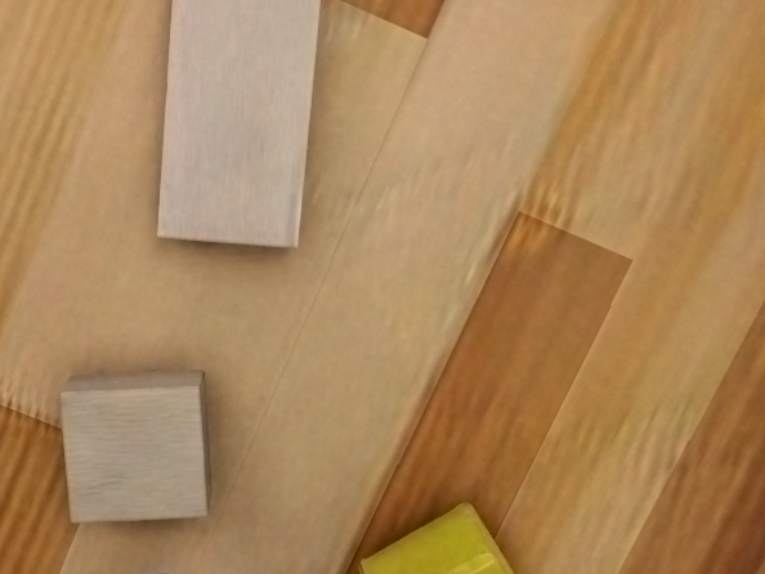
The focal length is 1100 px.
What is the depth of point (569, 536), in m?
0.257
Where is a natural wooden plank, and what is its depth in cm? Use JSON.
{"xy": [222, 70], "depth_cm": 21.7}
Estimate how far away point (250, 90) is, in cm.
21.8
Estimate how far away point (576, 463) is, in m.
0.253
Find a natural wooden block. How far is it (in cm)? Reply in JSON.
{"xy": [162, 440], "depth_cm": 23.5}
